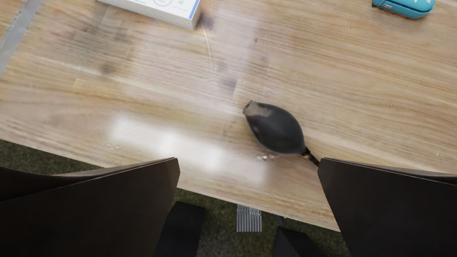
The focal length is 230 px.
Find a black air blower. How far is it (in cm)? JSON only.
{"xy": [286, 131], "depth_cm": 25.6}
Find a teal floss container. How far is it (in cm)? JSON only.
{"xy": [406, 3], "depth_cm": 34.0}
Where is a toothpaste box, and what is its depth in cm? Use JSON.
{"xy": [168, 2], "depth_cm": 29.9}
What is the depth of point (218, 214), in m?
1.078
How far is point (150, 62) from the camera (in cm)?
31.1
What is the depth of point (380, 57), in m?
0.346
